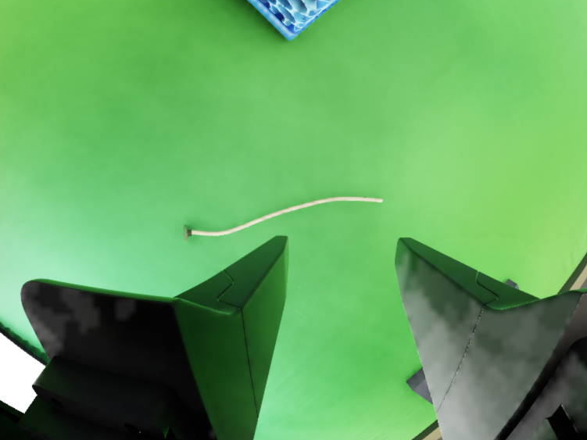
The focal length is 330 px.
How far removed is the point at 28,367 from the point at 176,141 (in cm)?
19.3

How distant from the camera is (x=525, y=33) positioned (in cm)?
19.1

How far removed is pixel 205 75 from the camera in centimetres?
15.8

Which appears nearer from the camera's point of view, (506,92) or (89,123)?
(89,123)

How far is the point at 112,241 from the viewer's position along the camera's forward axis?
17.3 cm

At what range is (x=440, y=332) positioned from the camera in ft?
0.23

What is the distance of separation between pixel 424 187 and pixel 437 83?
73 mm

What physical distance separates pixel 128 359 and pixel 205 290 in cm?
2.6

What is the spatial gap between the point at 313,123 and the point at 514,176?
0.18 metres

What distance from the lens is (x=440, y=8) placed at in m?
0.17

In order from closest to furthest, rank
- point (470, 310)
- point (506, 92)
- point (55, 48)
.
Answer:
point (470, 310)
point (55, 48)
point (506, 92)

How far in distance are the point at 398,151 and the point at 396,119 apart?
0.02m

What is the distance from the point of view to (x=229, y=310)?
5.5 centimetres

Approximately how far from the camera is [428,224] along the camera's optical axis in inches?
8.68

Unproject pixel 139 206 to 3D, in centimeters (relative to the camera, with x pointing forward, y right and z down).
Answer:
(17.1, -8.8, -0.7)

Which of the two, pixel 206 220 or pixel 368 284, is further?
pixel 368 284

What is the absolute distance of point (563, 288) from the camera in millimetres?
315

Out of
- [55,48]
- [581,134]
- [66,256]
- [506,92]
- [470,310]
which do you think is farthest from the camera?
[581,134]

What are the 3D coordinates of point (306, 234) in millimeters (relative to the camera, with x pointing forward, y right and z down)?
(200, 8, 9)

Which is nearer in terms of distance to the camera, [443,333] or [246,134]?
[443,333]

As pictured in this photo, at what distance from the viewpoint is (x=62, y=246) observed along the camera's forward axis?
0.17 meters

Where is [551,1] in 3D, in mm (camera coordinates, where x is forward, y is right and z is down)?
(186, 241, -204)
